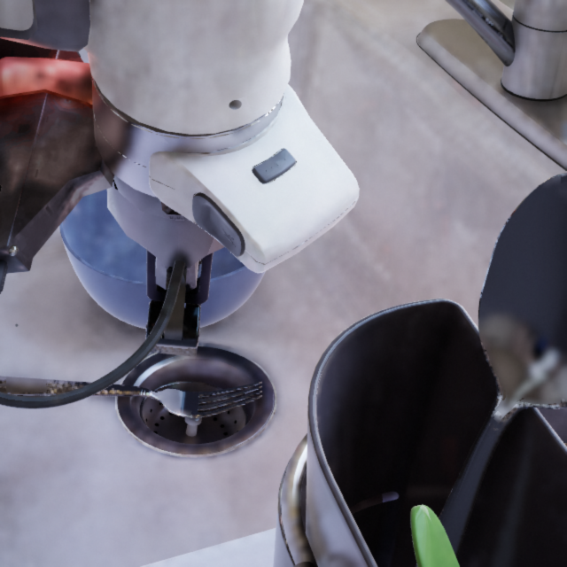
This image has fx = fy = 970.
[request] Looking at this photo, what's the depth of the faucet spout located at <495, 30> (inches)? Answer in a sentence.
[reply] Looking through the camera, the faucet spout located at <495, 30> is about 24.1 inches away.
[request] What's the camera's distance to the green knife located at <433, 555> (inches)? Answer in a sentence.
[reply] The camera sees the green knife located at <433, 555> at a depth of 6.0 inches.
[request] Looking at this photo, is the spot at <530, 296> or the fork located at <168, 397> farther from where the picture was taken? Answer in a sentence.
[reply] Ranking the spot at <530, 296> and the fork located at <168, 397> by depth, the farther comes out as the fork located at <168, 397>.
